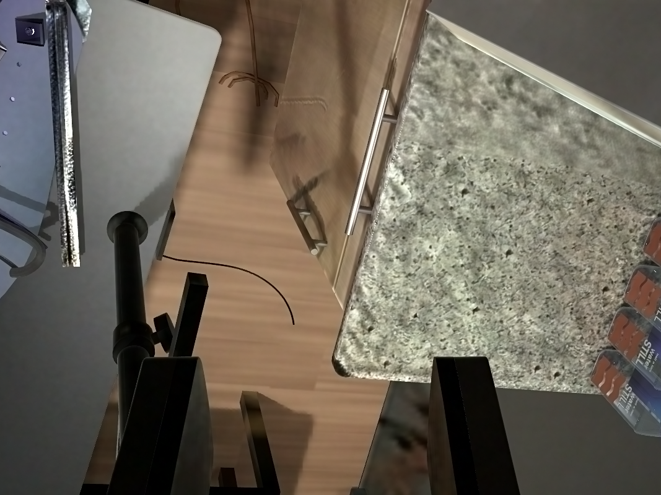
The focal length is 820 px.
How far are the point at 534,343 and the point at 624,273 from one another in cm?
16.0

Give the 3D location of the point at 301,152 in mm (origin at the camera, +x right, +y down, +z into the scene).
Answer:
(-53, -174, 1498)

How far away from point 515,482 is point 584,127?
3.274 ft

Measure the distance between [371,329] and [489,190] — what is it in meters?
0.238

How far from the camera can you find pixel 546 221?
1.077m

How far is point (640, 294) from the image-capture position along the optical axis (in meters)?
1.115

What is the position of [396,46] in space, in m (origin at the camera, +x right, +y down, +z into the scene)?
(0.088, -0.270, 1.095)

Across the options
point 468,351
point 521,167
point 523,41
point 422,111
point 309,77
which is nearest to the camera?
point 523,41

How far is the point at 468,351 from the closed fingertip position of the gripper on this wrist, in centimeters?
104.1

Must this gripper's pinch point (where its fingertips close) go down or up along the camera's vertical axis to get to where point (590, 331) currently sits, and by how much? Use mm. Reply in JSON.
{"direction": "down", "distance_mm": 98}

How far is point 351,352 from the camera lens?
1.093 m

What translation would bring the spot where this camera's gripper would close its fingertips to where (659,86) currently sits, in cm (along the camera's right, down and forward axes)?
(7.7, -6.0, 6.4)

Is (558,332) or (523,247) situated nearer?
(523,247)

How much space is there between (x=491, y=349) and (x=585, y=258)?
0.592 feet

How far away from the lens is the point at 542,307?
3.729 feet

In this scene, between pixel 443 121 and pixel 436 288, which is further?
pixel 436 288

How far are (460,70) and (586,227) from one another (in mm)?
296

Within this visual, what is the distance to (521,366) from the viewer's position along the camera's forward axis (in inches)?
46.17

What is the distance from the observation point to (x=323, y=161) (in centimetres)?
136.0

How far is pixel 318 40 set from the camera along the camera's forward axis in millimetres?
1477

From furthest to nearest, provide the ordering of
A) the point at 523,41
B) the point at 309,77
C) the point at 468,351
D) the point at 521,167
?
1. the point at 309,77
2. the point at 468,351
3. the point at 521,167
4. the point at 523,41

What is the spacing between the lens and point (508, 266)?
3.589ft

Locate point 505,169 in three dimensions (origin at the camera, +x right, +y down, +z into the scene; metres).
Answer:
(0.221, -0.098, 1.030)

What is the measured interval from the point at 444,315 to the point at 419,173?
0.699 feet

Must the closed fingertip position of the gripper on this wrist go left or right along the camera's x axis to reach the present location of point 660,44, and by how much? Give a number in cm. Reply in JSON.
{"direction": "right", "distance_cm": 8.0}

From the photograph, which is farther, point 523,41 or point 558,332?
point 558,332

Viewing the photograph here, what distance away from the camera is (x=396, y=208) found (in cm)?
101.7
